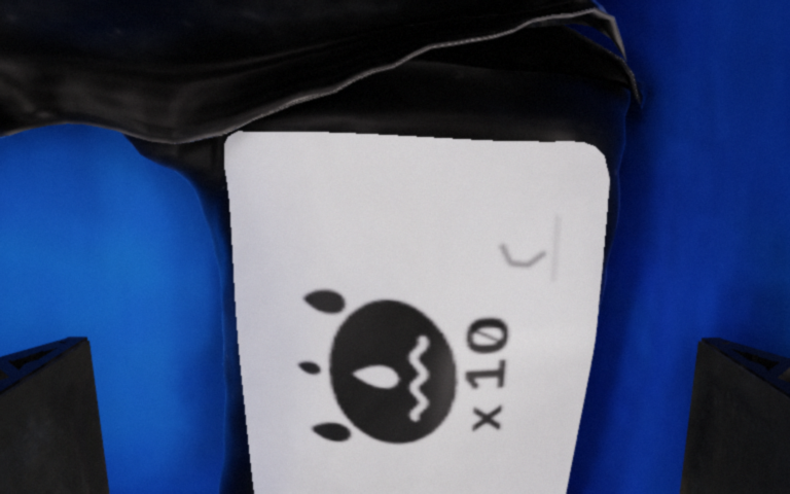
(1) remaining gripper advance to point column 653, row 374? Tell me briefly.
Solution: 0.6 centimeters more.
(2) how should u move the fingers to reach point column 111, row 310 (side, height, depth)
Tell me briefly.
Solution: 5.7 centimeters to the left, 0.4 centimeters up and 2.4 centimeters forward.
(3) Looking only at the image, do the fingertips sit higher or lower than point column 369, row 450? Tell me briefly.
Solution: The fingertips are higher in the image.
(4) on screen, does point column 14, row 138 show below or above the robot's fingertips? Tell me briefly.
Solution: In the image, point column 14, row 138 is above the robot's fingertips.
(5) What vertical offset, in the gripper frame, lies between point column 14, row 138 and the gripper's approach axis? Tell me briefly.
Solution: Roughly 3.8 centimeters up.
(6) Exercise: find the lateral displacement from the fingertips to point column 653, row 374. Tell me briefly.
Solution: 4.4 centimeters to the right, roughly.
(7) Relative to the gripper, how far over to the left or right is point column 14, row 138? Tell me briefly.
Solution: 6.6 centimeters to the left or so.
